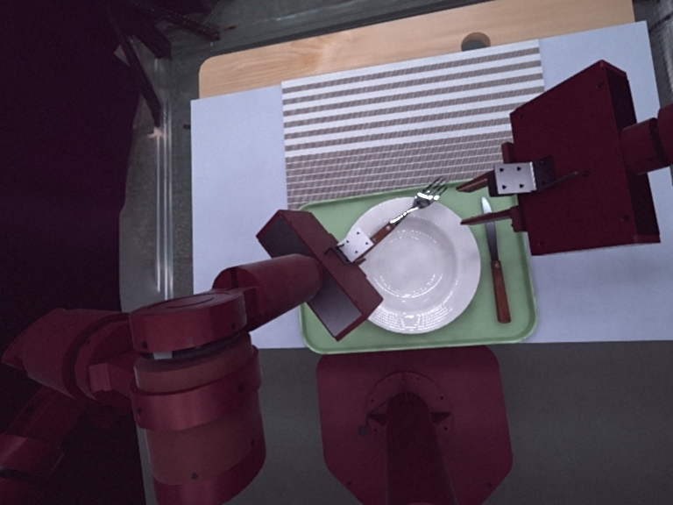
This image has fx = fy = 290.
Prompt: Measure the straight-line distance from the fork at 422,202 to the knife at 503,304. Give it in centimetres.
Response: roughly 20.7 cm

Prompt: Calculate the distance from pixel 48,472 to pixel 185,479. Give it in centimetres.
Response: roughly 26.4 cm

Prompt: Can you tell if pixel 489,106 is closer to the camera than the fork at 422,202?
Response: no

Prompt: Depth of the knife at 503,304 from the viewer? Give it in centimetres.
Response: roughly 45.7 cm

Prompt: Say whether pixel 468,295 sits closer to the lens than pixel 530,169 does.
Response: no

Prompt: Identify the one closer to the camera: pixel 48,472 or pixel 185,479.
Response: pixel 185,479

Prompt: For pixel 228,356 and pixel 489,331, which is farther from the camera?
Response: pixel 489,331

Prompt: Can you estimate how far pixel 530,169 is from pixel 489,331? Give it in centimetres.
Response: roughly 29.4 cm

